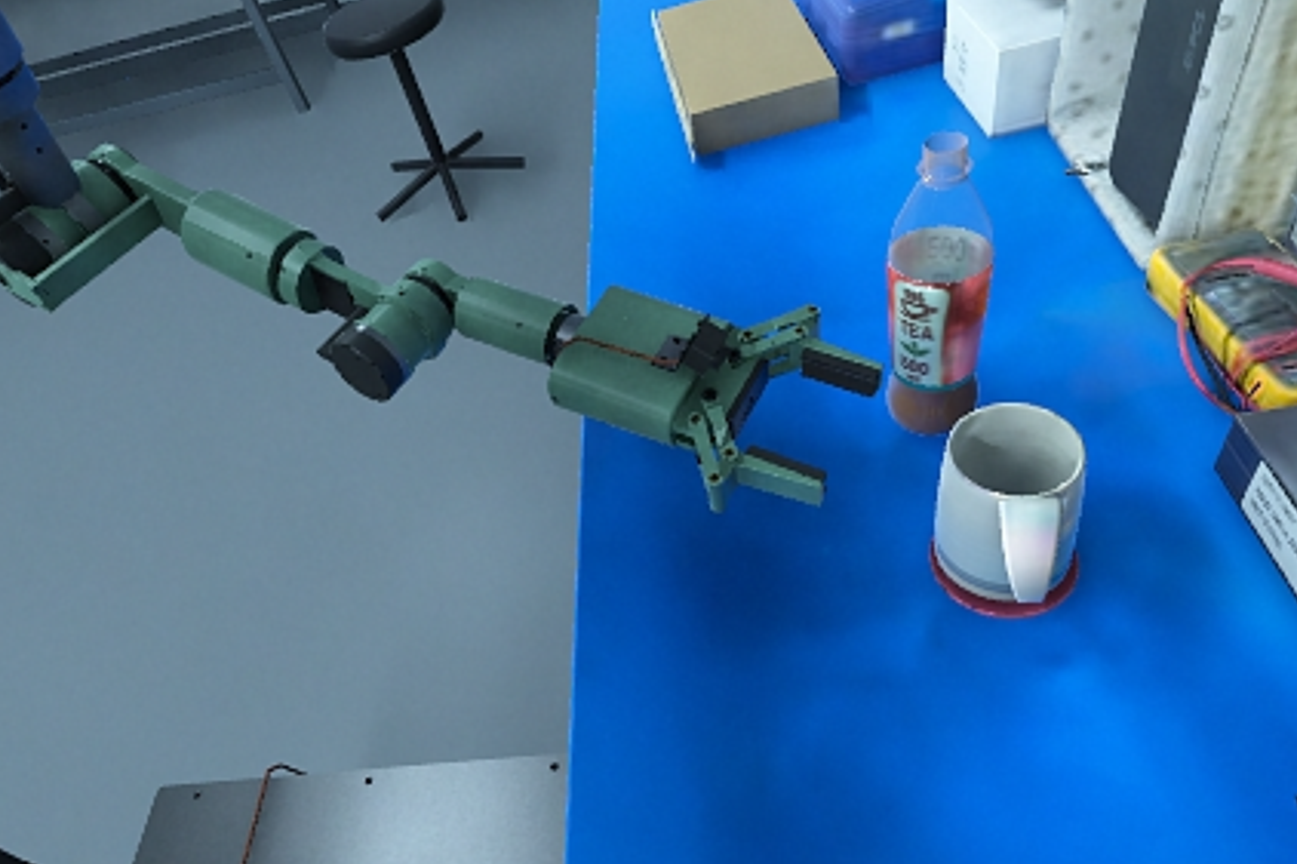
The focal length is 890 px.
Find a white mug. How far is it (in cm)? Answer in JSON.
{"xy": [1015, 478], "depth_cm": 58.9}
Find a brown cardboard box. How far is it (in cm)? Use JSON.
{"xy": [788, 81], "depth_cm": 96.0}
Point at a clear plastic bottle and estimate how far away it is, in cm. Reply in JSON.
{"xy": [932, 241], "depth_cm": 54.4}
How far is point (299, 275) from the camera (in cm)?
67.0
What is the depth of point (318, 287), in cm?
68.9
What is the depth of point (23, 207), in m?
0.688
